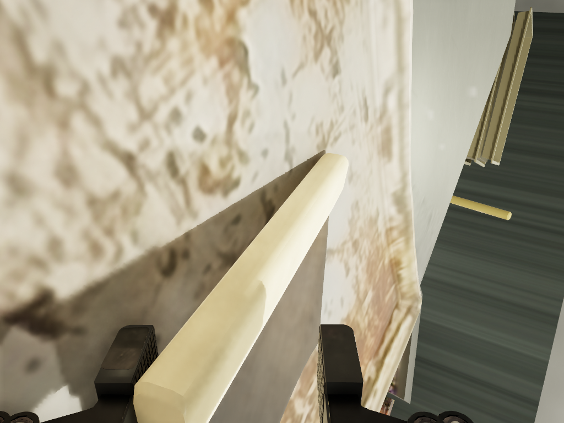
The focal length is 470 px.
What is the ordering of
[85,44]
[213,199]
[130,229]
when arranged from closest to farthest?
[85,44], [130,229], [213,199]

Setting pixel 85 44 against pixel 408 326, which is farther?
pixel 408 326

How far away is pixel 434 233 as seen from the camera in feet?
1.863

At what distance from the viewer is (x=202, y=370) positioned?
95mm

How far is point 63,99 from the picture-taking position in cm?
9.4

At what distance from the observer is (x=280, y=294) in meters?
0.144

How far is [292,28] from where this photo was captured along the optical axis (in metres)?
0.166

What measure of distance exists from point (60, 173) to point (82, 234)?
0.016 m

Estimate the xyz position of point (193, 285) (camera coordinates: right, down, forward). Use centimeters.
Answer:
(-2.9, 2.4, 15.2)

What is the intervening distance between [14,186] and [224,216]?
7.6cm

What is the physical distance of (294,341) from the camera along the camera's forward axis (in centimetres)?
21.6

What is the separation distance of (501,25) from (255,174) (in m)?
0.611

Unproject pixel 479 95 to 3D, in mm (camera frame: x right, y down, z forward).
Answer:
(261, -153, 615)

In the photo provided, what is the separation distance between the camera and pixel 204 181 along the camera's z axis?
14.4 cm

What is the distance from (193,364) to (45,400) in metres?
0.043

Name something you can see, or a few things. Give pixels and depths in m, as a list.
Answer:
- bench scraper (223, 339): 0.104 m

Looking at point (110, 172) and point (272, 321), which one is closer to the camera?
point (110, 172)

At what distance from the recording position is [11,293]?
96 mm
